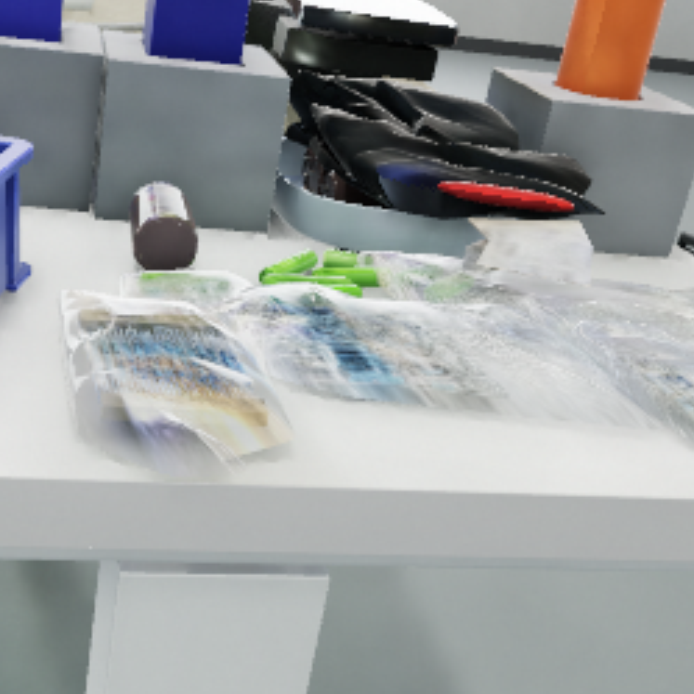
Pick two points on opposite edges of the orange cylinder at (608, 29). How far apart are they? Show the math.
True size ≈ 4.4 cm
Endpoints: (571, 20), (654, 40)
Apparent size = √((654 − 571)² + (40 − 20)²) = 85 px
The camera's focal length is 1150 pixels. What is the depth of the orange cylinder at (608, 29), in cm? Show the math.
Distance = focal length × true size / apparent size = 1150 × 4.4 / 85 = 59.5 cm
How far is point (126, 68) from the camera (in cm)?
54.5
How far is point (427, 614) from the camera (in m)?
1.61
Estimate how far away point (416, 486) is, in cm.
36.4
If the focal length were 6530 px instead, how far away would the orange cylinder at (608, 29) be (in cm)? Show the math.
Distance = focal length × true size / apparent size = 6530 × 4.4 / 85 = 338.0 cm
